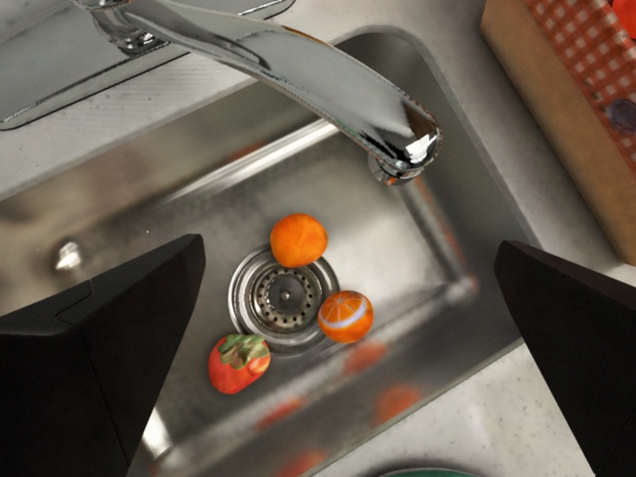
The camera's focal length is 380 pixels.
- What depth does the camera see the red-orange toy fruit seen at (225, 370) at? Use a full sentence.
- From where the picture was taken, the red-orange toy fruit seen at (225, 370) is about 0.361 meters away.
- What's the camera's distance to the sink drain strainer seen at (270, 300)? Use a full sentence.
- The z-distance from the camera to the sink drain strainer seen at (270, 300) is 0.438 meters.
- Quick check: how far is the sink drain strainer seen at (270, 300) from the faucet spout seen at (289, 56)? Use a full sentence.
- distance from the sink drain strainer seen at (270, 300) to the faucet spout seen at (289, 56) is roughly 0.334 meters
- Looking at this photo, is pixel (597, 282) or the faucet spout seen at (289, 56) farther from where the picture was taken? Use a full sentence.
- Depth comparison of pixel (597, 282) and the faucet spout seen at (289, 56): the farther is the faucet spout seen at (289, 56).
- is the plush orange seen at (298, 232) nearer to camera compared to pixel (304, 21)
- No
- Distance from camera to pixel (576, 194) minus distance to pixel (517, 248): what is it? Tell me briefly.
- The range offset of pixel (576, 194) beyond pixel (517, 248) is 0.189 meters.
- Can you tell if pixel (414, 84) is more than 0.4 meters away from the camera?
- No
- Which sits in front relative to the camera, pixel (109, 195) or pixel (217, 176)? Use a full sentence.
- Of pixel (217, 176) and pixel (109, 195), the one nearer the lens is pixel (109, 195).
